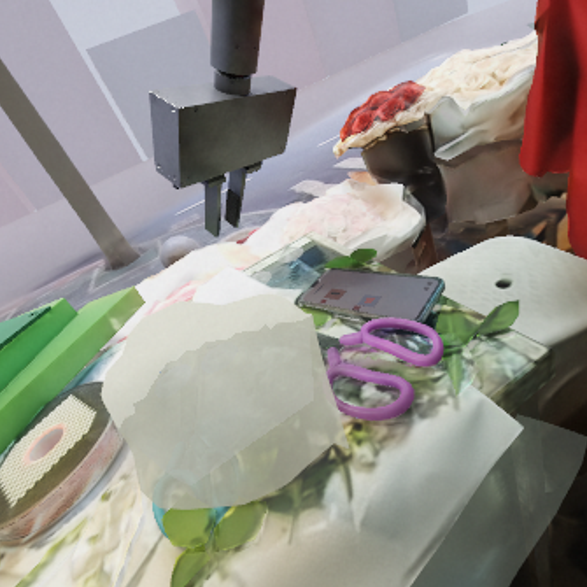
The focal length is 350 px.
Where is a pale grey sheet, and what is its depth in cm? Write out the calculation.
Position in the image: (242, 356)
Edges: (117, 428), (325, 371)
Apparent span = √((325 - 117)² + (428 - 371)²) = 216 px
Physical span ≈ 18.4 cm
Distance from the camera = focal length · physical span / apparent span = 350 · 18.4 / 216 = 29.8 cm
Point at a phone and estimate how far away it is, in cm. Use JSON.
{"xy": [370, 291], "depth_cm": 38.6}
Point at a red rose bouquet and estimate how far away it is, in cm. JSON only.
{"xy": [391, 142], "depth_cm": 86.5}
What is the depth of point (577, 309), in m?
0.511
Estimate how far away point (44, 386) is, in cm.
41.8
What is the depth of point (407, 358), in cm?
28.3
